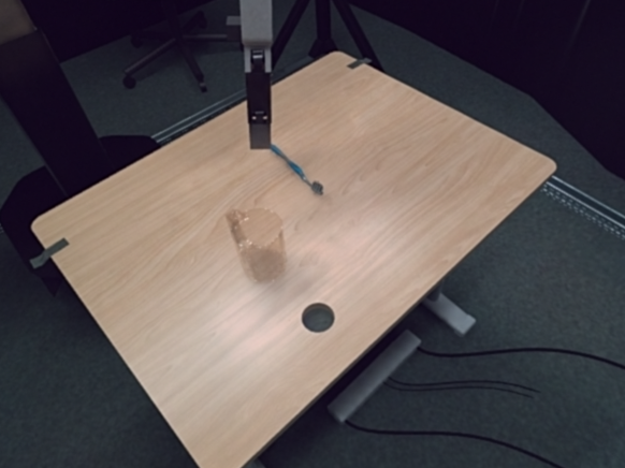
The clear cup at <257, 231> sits 747 mm from the camera.
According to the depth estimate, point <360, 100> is 1030 mm from the camera.
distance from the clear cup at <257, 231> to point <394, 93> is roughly 502 mm
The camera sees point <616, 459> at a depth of 1129 mm.
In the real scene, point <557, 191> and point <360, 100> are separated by 953 mm, point to point.
